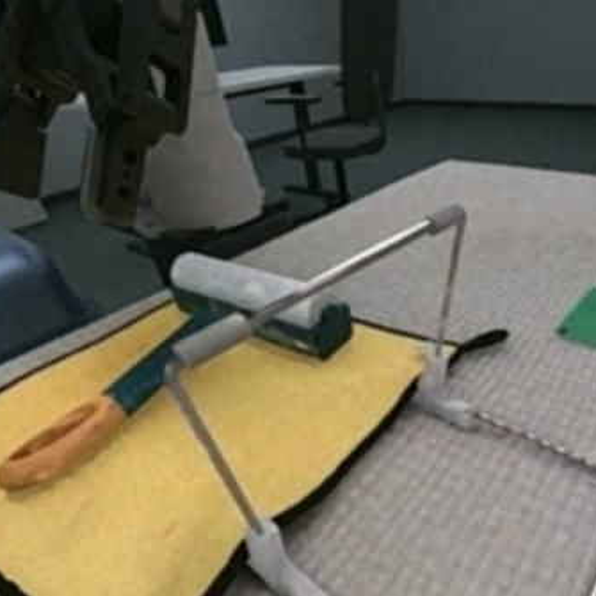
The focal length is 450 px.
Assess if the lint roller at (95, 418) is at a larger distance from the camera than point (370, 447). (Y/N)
Y.
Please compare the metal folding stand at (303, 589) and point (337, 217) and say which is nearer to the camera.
The metal folding stand at (303, 589).
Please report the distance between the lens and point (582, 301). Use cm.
34.4 cm.
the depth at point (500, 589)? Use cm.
16.4 cm.
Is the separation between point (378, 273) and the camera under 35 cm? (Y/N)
N.
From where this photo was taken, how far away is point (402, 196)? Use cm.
67.6 cm.
